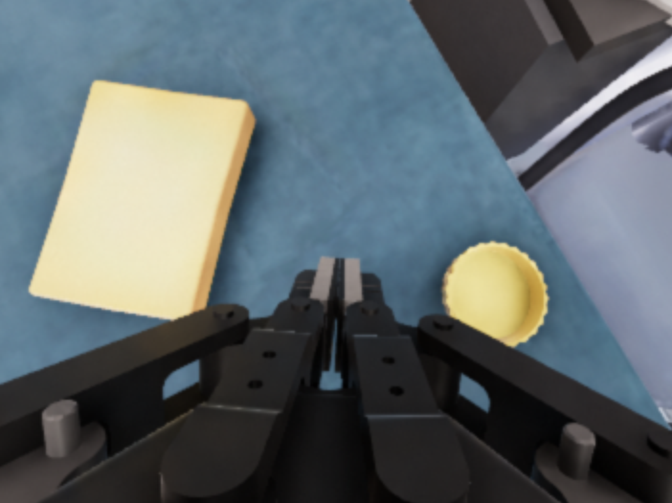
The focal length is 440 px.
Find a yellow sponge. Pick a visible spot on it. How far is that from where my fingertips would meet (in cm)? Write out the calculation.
Where the fingertips would meet: pixel (338, 292), depth ≈ 15.2 cm
Yellow sponge: pixel (165, 157), depth ≈ 19.4 cm
Forward = object depth − fingertip depth = 19.4 − 15.2 = 4.2 cm
Right of the fingertips ≈ -7.8 cm
Down from the fingertips ≈ -5.1 cm
Distance = √(forward² + right² + down²) = √(4.2² + (-7.8)² + (-5.1)²) = 10.2 cm
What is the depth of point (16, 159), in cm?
21.8
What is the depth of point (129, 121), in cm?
19.7
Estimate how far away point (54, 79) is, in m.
0.227
